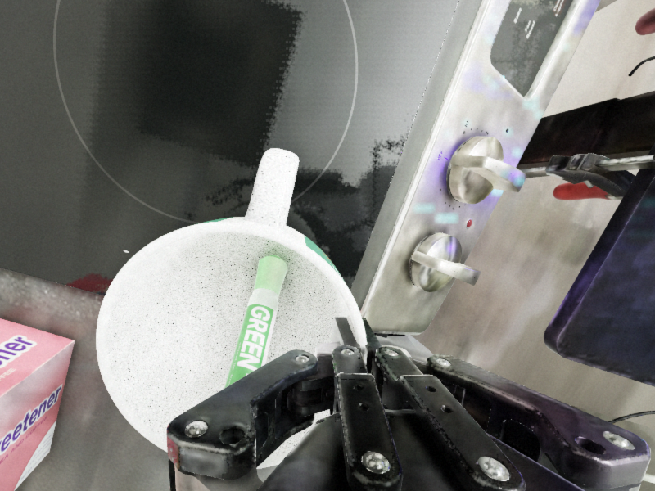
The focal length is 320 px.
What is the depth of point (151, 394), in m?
0.165
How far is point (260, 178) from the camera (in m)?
0.137
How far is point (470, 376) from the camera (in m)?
0.112
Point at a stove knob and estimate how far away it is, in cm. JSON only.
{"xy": [472, 159], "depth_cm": 22.6}
